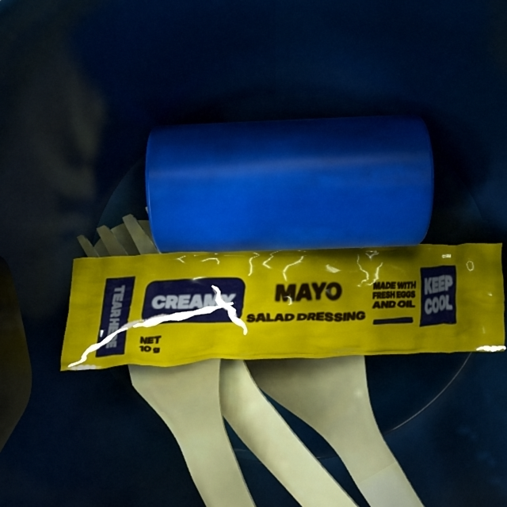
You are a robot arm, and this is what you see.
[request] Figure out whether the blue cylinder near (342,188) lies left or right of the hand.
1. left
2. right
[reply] 2.
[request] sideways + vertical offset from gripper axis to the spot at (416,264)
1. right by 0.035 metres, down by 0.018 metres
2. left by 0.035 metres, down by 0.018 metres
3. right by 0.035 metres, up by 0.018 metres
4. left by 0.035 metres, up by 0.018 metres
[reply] 1.
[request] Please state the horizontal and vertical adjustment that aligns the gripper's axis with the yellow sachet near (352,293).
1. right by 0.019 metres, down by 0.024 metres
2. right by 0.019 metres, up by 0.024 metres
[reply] 1.
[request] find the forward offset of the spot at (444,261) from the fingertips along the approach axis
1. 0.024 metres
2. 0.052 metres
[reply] 2.
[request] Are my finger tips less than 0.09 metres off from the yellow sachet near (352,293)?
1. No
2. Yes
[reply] 2.
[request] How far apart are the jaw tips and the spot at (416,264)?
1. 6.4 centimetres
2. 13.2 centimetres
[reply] 1.
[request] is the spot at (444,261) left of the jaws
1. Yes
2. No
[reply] 2.
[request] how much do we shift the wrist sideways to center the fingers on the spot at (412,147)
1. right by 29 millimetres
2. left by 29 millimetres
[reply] 1.
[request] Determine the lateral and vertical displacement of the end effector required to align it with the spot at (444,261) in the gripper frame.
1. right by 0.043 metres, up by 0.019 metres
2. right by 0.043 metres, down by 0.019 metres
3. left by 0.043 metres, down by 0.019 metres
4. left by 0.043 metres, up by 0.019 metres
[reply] 2.
